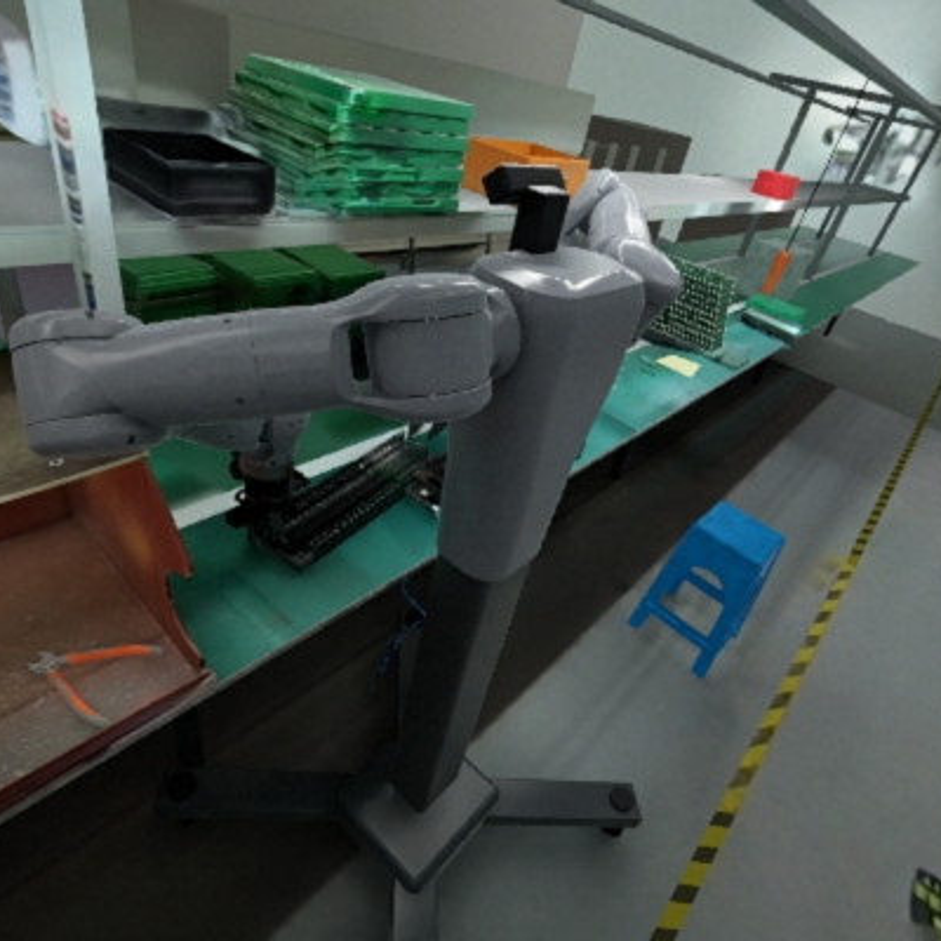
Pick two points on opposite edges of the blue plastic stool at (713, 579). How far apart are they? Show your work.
Real size ≈ 42.8 cm
Opposite edges: (679, 632), (755, 518)
Size in the image = sqrt((755 - 679)^2 + (632 - 518)^2) = 137 px
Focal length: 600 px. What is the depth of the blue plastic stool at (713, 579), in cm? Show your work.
Depth = focal length * real size / size in the image = 600 * 42.8 / 137 = 187.4 cm
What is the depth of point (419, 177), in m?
1.044
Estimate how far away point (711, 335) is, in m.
2.200
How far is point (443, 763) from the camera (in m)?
1.118
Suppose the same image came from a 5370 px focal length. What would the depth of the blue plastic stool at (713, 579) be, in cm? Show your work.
Depth = focal length * real size / size in the image = 5370 * 42.8 / 137 = 1677.6 cm
